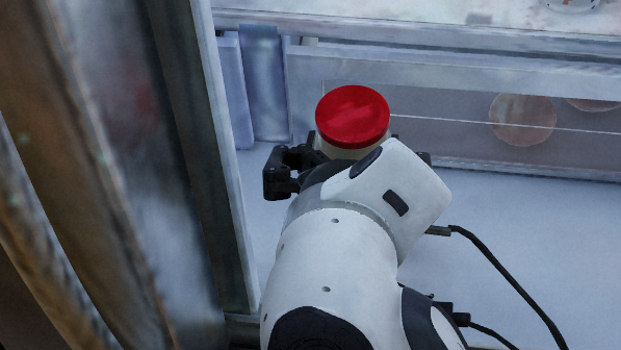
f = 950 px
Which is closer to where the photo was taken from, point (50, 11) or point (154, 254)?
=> Point (50, 11)
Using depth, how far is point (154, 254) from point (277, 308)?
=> Approximately 9.8 cm
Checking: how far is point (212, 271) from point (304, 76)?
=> Approximately 21.8 cm
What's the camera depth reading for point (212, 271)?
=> Approximately 82.4 cm
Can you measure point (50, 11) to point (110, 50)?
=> Approximately 8.0 cm
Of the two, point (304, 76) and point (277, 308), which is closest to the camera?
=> Point (277, 308)
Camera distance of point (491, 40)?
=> Approximately 87.0 cm
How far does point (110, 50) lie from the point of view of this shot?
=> Approximately 49.9 cm
